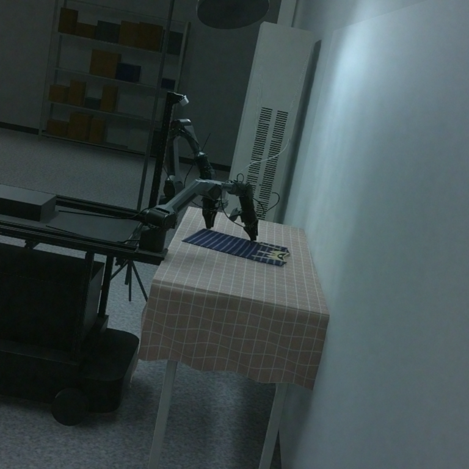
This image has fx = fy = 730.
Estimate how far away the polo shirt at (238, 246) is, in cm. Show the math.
Real span: about 40.6 cm
Edge pixels: (191, 235), (284, 257)
Span in the image = sqrt((284 - 191)^2 + (257 - 235)^2) = 96 px
Depth = focal length * real span / span in the image = 730 * 40.6 / 96 = 308.7 cm
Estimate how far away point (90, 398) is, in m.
2.922
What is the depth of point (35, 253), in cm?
321.3
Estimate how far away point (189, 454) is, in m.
2.868
